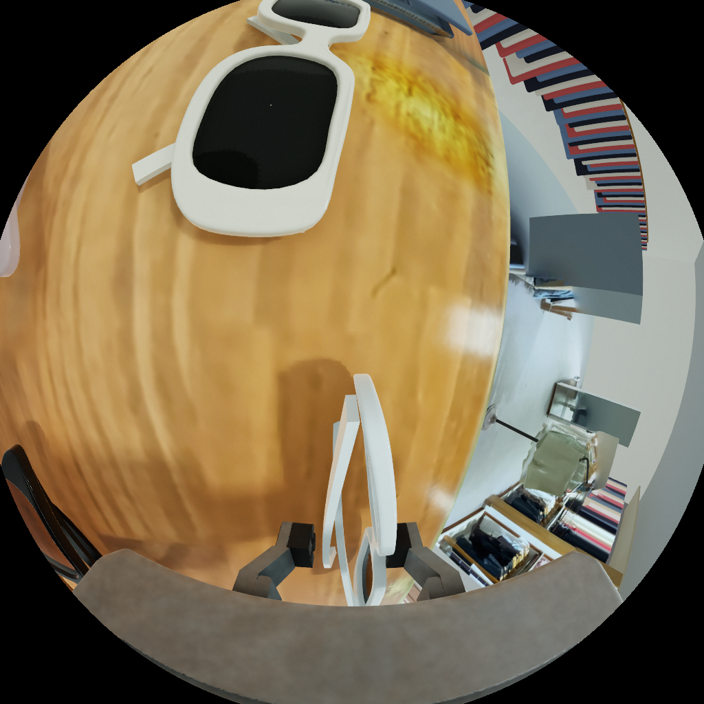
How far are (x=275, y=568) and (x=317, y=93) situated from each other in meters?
0.169

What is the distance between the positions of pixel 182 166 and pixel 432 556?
156 mm

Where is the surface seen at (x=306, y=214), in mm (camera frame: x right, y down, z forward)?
(-12, -37, 61)

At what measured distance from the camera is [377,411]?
0.211ft

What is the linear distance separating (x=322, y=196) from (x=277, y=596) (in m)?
0.141

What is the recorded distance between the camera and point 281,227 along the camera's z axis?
0.060m

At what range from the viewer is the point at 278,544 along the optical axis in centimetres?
8.3

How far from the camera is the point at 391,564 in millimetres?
85

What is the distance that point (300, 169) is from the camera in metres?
0.057

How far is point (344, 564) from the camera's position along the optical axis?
9.0cm

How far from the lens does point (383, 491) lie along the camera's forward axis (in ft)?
0.205

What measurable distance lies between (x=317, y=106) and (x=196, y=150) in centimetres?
3.7

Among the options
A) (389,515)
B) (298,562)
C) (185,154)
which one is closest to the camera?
(185,154)

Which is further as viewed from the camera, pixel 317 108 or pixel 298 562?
pixel 298 562

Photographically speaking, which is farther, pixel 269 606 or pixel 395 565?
pixel 395 565

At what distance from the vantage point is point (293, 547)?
0.082 m

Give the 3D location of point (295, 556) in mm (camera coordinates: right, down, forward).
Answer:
(-24, 89, 84)
